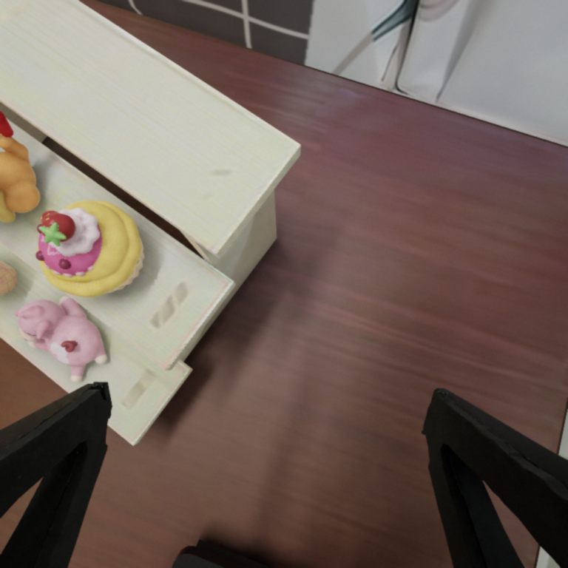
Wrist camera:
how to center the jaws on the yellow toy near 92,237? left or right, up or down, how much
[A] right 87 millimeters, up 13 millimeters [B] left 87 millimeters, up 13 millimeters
B
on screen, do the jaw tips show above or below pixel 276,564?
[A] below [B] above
B
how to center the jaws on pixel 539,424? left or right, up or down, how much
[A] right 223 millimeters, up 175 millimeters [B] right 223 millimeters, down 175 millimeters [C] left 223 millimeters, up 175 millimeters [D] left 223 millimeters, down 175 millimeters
B
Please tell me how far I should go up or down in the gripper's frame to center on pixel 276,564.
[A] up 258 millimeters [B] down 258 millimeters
B
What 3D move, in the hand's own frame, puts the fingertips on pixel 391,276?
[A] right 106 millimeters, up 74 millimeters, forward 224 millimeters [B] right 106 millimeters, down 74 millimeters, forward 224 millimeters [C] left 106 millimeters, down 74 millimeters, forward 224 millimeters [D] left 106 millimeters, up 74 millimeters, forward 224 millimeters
B
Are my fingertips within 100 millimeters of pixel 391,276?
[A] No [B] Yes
A
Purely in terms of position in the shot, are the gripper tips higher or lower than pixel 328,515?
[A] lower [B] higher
B
